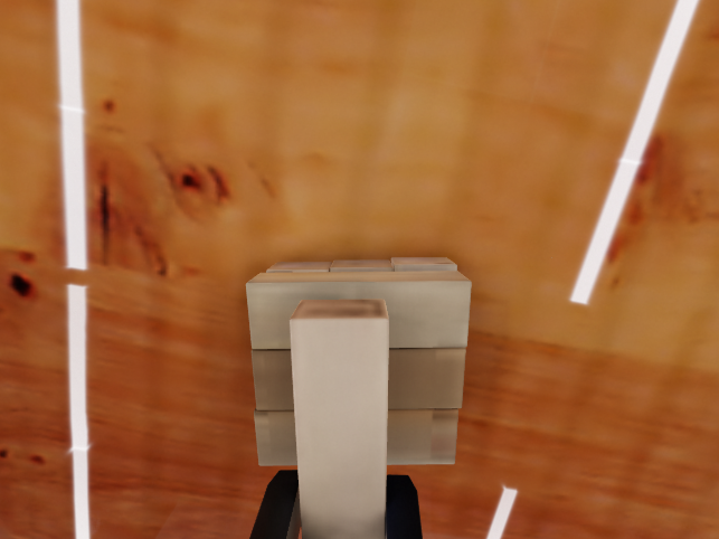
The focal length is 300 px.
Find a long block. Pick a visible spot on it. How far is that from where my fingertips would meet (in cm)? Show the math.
Where the fingertips would meet: pixel (345, 496), depth ≈ 9.4 cm
Long block: pixel (342, 478), depth ≈ 8.0 cm
Forward = object depth - fingertip depth = 8.0 - 9.4 = -1.4 cm
Right of the fingertips ≈ 0.0 cm
Down from the fingertips ≈ -1.6 cm
Straight-line distance = √(forward² + right² + down²) = √((-1.4)² + 0.0² + (-1.6)²) = 2.1 cm
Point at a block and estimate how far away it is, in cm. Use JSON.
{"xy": [400, 264], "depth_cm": 11.2}
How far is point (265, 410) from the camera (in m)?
0.108
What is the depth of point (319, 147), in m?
0.117
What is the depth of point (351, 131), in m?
0.116
